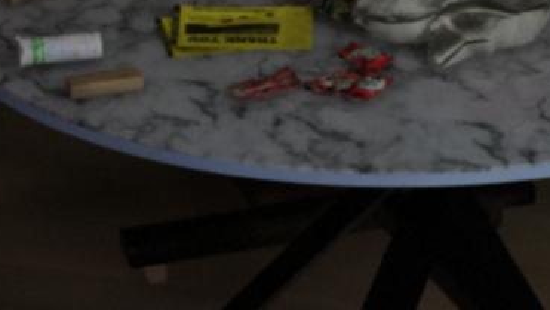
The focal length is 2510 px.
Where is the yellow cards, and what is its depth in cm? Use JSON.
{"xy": [298, 33], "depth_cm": 268.5}
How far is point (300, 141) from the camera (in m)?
2.46
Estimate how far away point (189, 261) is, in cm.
375.1
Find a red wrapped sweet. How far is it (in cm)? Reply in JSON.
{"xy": [363, 54], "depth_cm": 261.5}
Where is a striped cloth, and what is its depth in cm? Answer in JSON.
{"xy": [492, 11], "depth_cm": 262.9}
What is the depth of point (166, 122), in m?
2.50
